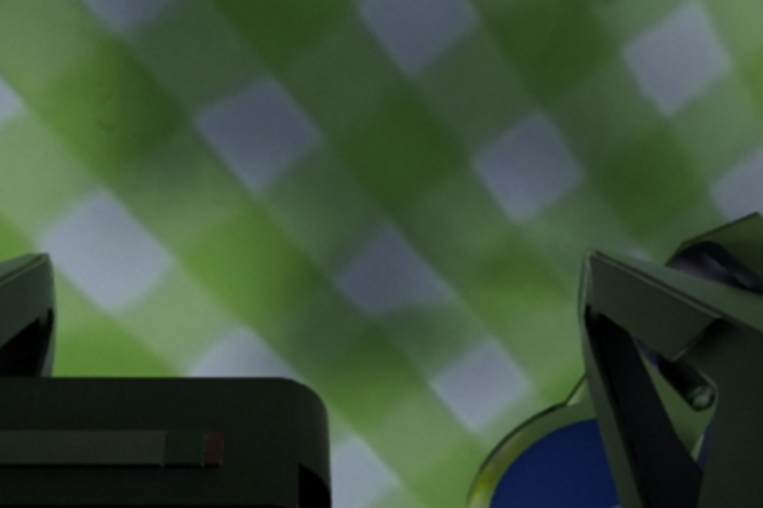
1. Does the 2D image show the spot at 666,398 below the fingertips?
yes
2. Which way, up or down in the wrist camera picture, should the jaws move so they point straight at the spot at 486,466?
down
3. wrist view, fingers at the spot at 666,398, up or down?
down
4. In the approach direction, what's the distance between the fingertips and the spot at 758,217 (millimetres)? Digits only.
156
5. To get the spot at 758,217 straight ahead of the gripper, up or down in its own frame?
down
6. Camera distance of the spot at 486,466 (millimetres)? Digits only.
380
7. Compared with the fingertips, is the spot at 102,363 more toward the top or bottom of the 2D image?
bottom
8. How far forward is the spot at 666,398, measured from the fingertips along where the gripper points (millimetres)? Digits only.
150
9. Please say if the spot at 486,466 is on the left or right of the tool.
right
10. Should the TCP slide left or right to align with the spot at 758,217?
right
